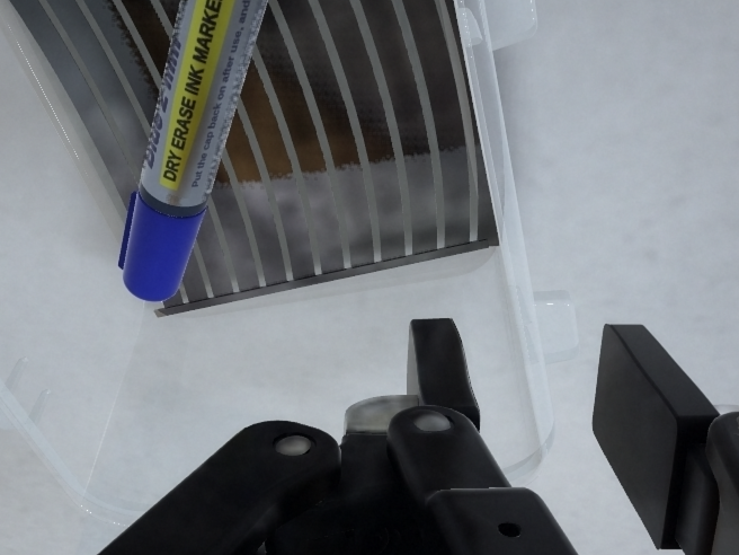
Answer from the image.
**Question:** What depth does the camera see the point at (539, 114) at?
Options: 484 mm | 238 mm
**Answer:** 238 mm

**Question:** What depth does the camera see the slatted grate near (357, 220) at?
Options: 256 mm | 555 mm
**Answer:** 256 mm

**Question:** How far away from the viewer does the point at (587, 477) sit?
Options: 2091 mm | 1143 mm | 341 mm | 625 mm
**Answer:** 341 mm

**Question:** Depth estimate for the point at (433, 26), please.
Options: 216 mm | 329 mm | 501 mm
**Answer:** 216 mm

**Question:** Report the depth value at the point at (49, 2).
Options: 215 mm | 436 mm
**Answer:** 215 mm

